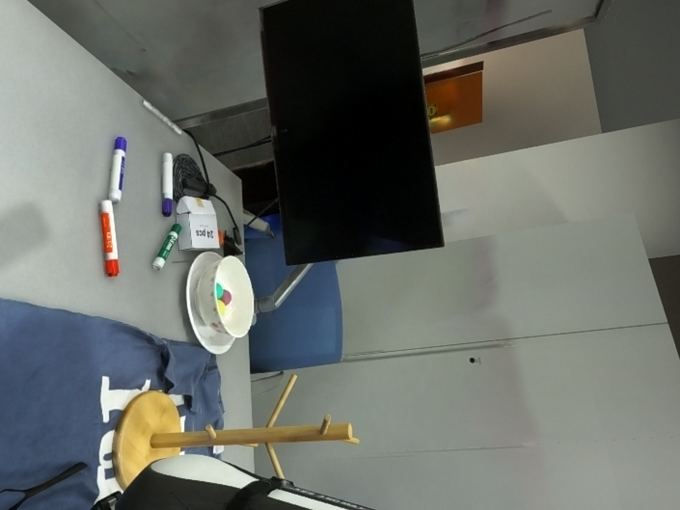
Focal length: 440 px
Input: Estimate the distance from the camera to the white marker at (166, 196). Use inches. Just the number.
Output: 34
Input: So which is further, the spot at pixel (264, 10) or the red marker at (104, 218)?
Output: spot at pixel (264, 10)
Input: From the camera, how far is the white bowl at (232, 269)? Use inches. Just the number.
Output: 40
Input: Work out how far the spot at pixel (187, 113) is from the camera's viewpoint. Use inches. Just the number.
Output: 74
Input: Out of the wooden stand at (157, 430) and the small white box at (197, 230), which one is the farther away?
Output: small white box
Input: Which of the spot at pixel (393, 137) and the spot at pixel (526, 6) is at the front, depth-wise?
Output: spot at pixel (393, 137)
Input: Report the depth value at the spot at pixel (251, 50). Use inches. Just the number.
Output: 61
